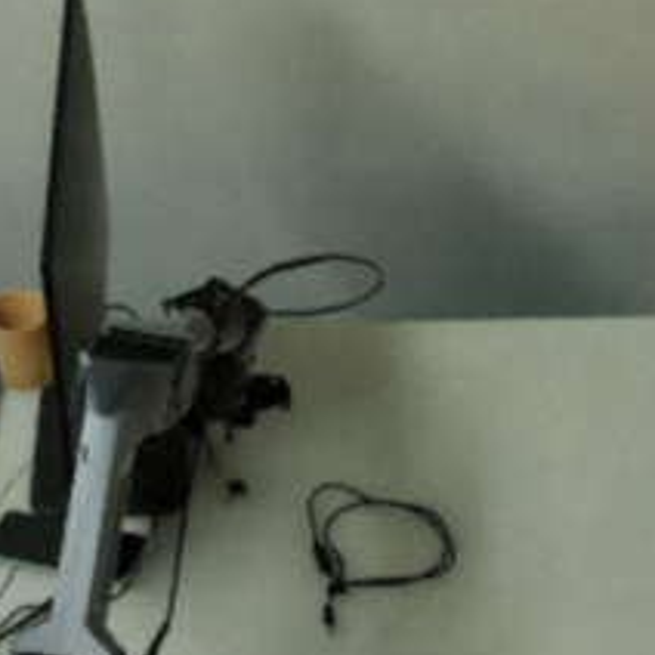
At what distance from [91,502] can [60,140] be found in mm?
414

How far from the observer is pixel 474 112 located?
3.546 m

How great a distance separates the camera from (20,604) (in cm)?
282.8

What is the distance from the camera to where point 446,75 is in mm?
3519

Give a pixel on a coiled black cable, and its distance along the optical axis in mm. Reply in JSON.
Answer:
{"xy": [381, 582], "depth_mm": 2826}

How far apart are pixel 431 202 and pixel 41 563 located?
3.107ft

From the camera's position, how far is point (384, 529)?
2897 millimetres

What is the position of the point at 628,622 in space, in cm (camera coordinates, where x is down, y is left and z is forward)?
(27.5, -28.1, 277.1)

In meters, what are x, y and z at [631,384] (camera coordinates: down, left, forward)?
(0.059, -0.316, 3.074)

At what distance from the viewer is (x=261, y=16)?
11.469 ft

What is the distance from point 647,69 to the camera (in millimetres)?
3489

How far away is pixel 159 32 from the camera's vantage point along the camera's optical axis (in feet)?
11.552

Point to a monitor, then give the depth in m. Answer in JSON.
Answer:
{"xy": [81, 180], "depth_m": 2.784}

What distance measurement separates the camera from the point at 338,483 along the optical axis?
9.708ft

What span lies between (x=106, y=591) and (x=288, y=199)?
1.200m
